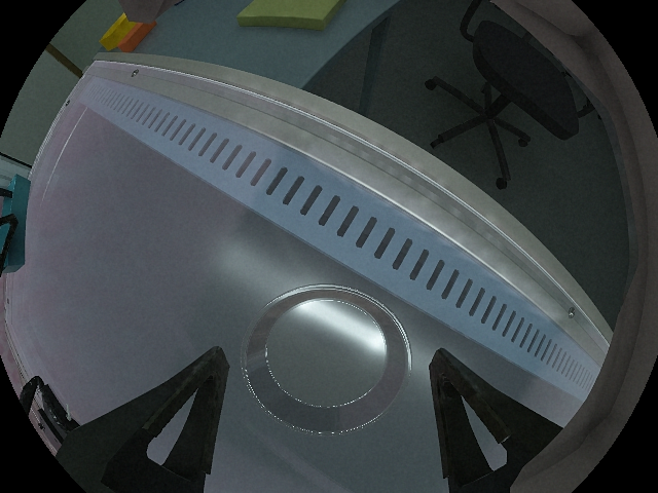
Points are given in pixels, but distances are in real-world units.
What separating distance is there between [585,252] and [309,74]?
1.76m

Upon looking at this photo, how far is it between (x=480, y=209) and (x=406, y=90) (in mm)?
1139

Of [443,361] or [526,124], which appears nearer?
[443,361]

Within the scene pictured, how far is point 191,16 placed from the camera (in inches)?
10.61

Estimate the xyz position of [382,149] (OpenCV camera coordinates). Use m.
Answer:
(0.029, -0.053, 0.121)

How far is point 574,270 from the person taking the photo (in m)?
0.86

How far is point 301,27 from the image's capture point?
0.821ft

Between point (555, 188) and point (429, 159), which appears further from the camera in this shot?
point (555, 188)

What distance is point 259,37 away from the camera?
0.26 m

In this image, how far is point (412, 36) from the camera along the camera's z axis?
0.98 metres

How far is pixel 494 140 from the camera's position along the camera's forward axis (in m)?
0.81

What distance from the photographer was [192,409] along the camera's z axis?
0.07 m

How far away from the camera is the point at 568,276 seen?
112 millimetres

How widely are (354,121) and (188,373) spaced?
0.14 meters

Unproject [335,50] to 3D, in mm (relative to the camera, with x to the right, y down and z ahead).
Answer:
(9, -268, 250)

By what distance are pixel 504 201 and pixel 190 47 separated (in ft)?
4.06

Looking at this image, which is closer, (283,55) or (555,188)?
(283,55)
